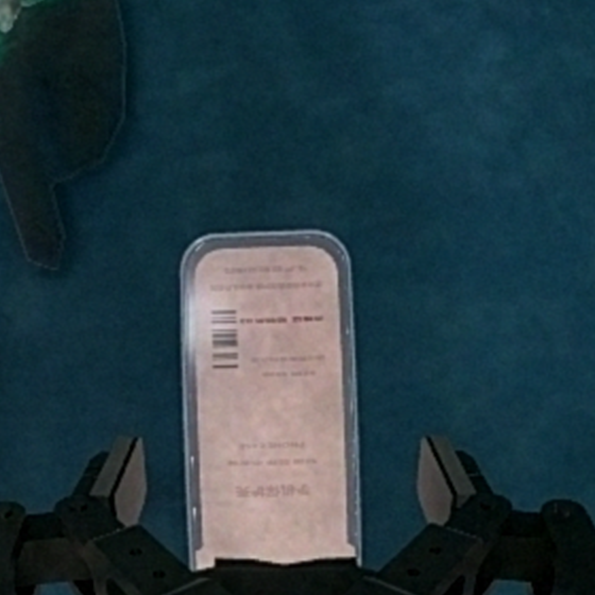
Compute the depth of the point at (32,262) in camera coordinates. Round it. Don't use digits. Eleven inches.
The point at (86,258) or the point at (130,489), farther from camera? The point at (86,258).
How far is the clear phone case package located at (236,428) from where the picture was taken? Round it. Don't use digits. Ten inches.
